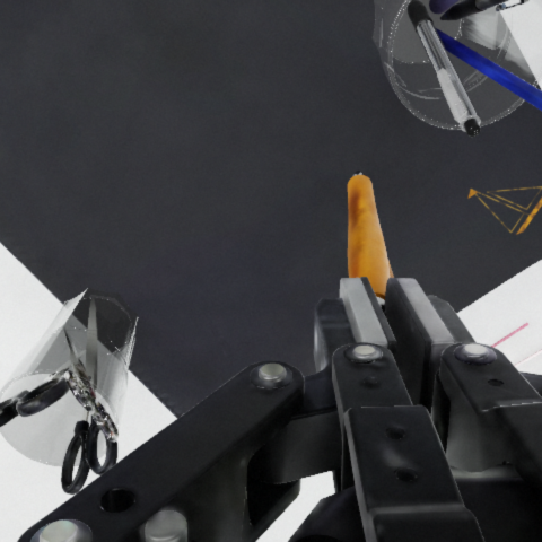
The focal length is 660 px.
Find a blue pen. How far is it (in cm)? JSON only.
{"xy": [468, 57], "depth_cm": 35.1}
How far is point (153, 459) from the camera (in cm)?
9.7
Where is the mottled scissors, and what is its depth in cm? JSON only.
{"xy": [108, 424], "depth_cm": 41.2}
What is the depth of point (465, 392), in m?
0.113
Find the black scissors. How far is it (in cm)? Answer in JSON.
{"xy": [10, 409], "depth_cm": 38.3}
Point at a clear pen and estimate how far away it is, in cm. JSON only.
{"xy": [430, 42], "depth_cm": 36.0}
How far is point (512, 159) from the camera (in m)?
0.460
